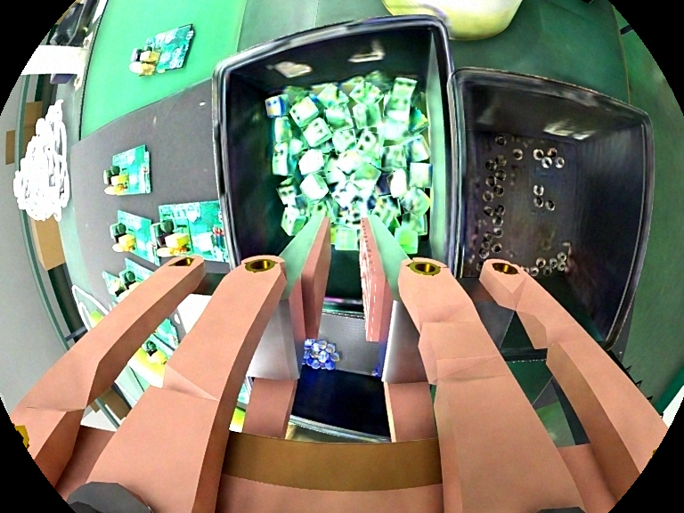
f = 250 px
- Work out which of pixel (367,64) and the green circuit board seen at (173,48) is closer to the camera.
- That would be pixel (367,64).
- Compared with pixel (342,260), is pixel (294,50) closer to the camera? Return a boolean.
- True
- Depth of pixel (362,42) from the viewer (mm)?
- Approximately 74 mm.
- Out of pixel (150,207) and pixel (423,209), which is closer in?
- Pixel (423,209), I think.
